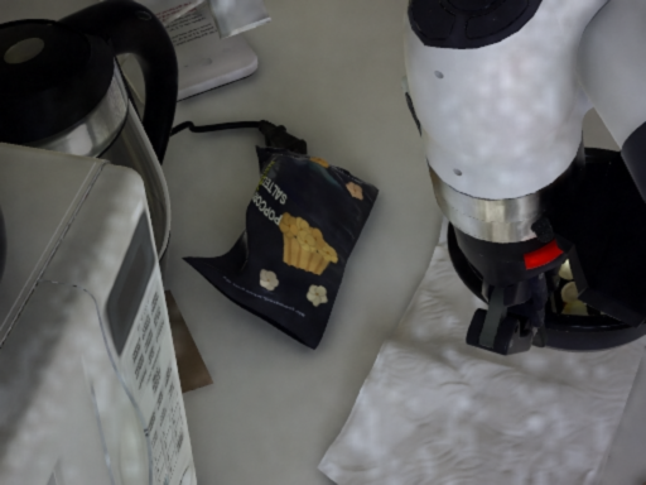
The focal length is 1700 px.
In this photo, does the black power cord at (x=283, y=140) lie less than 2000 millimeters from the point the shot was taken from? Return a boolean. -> True
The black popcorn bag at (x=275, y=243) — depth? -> 1280 millimeters
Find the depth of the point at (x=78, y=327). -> 894 millimeters
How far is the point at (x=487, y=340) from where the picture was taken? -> 1029 millimeters
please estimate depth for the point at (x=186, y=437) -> 1124 millimeters
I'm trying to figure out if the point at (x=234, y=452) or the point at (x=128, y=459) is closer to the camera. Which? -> The point at (x=128, y=459)
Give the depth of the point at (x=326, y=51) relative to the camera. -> 1531 millimeters
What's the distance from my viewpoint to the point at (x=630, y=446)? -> 1194 millimeters
